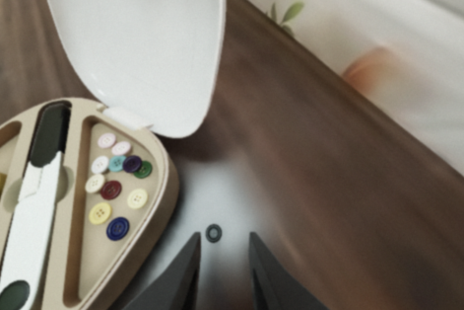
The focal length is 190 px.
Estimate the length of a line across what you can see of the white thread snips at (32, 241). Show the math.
Actual size ≈ 2.0 cm
Opposite edges: (8, 236), (51, 245)
Size in the image = √((51 - 8)² + (245 - 236)²) = 44 px
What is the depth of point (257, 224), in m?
0.135
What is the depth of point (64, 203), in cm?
9.7
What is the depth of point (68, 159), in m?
0.109
